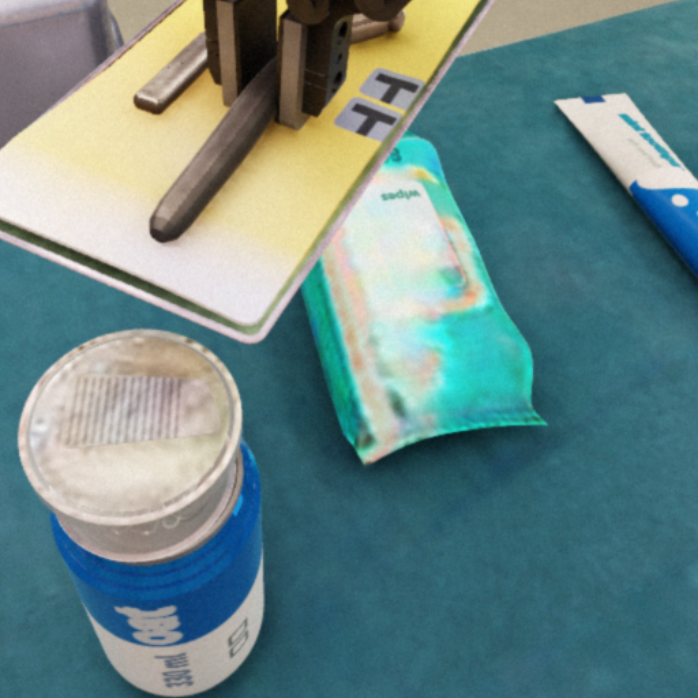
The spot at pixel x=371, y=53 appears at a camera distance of 25.7cm.
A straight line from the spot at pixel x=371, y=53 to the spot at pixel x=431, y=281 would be 16.2cm long.
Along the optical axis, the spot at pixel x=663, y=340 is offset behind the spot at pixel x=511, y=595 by 8.4cm.
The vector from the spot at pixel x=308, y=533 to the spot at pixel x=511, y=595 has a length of 8.6cm.
